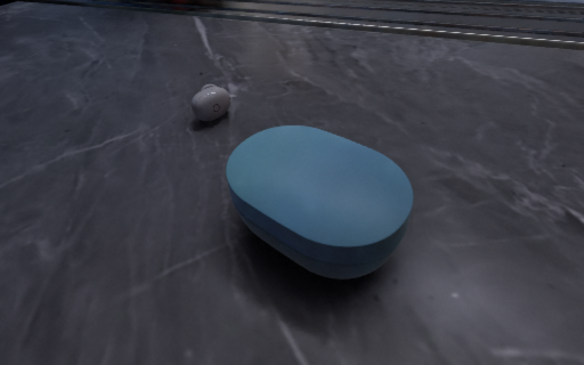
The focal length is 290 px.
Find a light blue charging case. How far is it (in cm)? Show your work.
Pixel: (289, 188)
Opposite edges: (230, 154), (401, 240)
Apparent size = sqrt((401 - 230)**2 + (240 - 154)**2) = 191 px
True size ~ 5.7 cm
Distance from the camera = focal length * true size / apparent size = 290 * 5.7 / 191 = 8.7 cm
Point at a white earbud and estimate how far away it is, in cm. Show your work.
Pixel: (218, 103)
Opposite edges: (196, 117), (225, 88)
Apparent size = sqrt((225 - 196)**2 + (117 - 88)**2) = 41 px
True size ~ 2.1 cm
Distance from the camera = focal length * true size / apparent size = 290 * 2.1 / 41 = 14.9 cm
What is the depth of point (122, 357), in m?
0.079
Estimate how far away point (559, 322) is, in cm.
7.7
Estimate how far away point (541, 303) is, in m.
0.080
